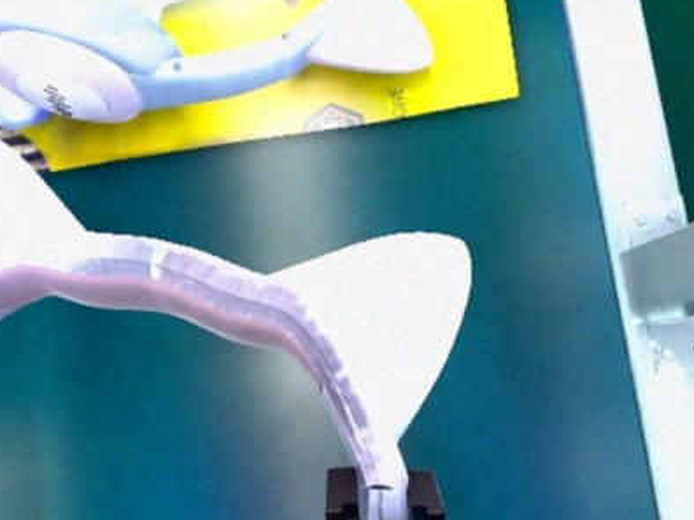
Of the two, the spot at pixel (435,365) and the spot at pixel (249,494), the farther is the spot at pixel (249,494).
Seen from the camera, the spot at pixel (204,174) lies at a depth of 32.9 cm.
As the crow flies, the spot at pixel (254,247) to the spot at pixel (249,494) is 12.4 cm.
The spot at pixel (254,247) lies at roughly 32.3 cm from the camera.
